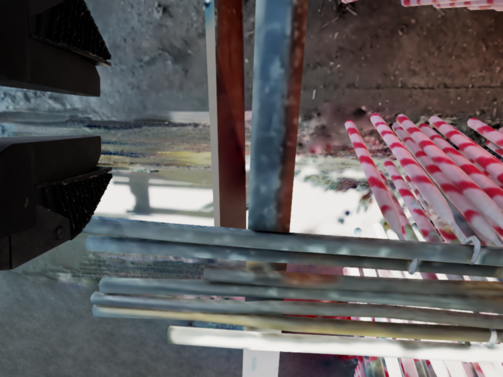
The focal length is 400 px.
### Right or left: which way to slide the gripper toward the grey rod at x=296, y=244? Answer in JSON.
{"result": "right"}

### Do you need to move left to be aligned with the drying rack at x=268, y=144? Answer in JSON.
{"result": false}

### what sideways move puts the gripper in line with the surface at x=188, y=244, in millimetres? Answer in JSON. Positive means right.
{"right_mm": 31}

### How far ahead of the fingertips is the drying rack at x=268, y=144, measured along the gripper's pointing direction, in millimetres? Answer in JSON.
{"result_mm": 40}

### Which one is closer to the fingertips here, the surface at x=104, y=301 or the surface at x=428, y=288? Answer in JSON.
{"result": "surface at x=104, y=301"}

